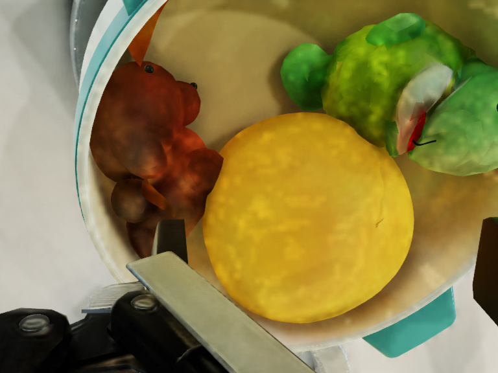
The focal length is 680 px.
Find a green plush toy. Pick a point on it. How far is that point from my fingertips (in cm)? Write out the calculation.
Where the fingertips would meet: pixel (326, 243), depth ≈ 17.0 cm
Green plush toy: pixel (387, 70), depth ≈ 18.9 cm
Forward = object depth - fingertip depth = 18.9 - 17.0 = 1.9 cm
Right of the fingertips ≈ 2.1 cm
Down from the fingertips ≈ -4.6 cm
Straight-line distance = √(forward² + right² + down²) = √(1.9² + 2.1² + (-4.6)²) = 5.4 cm
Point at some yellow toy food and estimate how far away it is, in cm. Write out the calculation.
Pixel: (286, 220)
Edges: (205, 243), (408, 188)
Size in the image = √((408 - 205)² + (243 - 188)²) = 210 px
Physical size ≈ 6.0 cm
Depth = focal length · physical size / size in the image = 680 · 6.0 / 210 = 19.4 cm
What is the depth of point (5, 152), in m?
0.253
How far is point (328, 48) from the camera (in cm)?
22.4
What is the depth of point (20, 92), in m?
0.244
